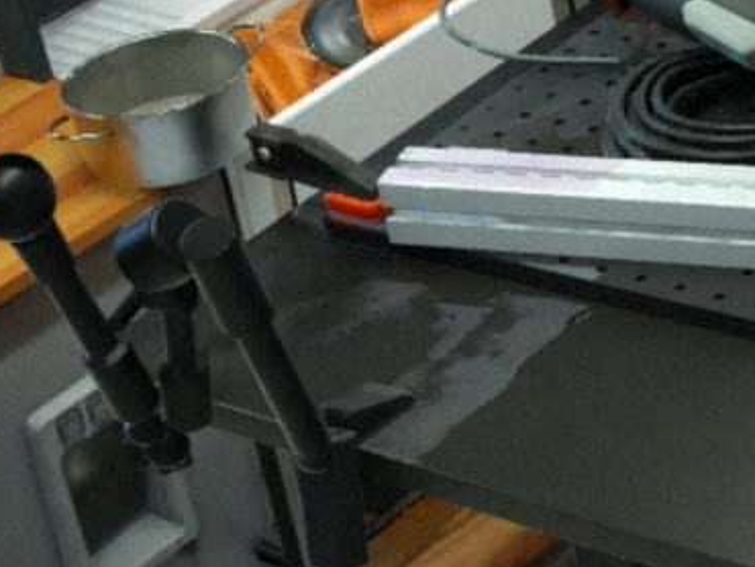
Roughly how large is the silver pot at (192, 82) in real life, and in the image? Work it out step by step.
True size: about 13.0 cm
Opposite edges: (59, 117), (252, 100)
Size in the image = sqrt((252 - 59)^2 + (117 - 100)^2) = 194 px
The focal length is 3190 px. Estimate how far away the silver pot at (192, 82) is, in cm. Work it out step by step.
Depth = focal length * true size / size in the image = 3190 * 13.0 / 194 = 213.8 cm
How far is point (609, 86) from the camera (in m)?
1.86
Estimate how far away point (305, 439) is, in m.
1.56
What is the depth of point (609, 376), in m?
1.61
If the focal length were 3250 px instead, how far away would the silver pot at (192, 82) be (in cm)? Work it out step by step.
Depth = focal length * true size / size in the image = 3250 * 13.0 / 194 = 217.8 cm
